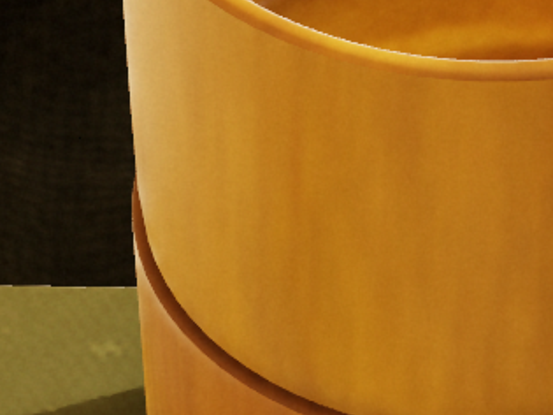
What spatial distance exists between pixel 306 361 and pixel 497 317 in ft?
0.084

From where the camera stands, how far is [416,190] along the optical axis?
0.410 metres

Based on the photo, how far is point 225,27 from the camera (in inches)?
16.06

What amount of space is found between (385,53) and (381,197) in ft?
0.065

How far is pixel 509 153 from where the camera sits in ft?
1.329

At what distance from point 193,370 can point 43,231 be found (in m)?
0.418

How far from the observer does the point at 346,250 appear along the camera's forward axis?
420 mm

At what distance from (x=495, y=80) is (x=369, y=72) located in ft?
0.044

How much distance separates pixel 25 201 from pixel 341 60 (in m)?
0.476

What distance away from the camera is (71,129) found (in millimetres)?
897

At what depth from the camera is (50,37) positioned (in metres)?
0.902

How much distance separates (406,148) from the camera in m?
0.406

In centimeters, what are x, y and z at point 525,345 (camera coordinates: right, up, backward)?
(2.8, -1.6, -42.6)

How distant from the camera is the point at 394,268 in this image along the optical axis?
1.376ft

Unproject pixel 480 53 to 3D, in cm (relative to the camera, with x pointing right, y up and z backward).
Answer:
(2.5, 1.9, -47.3)

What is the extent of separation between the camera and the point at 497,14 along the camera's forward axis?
0.478 meters

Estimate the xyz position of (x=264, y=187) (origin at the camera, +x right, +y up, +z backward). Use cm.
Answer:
(-0.1, 0.2, -42.0)
